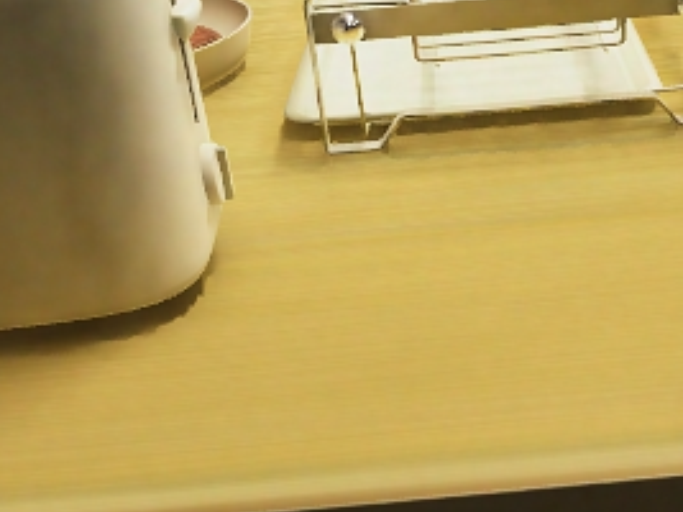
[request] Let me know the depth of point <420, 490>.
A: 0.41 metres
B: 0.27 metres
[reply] A
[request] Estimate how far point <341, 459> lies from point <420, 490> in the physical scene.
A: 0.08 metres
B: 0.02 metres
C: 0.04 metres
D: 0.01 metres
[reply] C
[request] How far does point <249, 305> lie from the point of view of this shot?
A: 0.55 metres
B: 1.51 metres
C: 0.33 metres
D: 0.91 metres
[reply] A
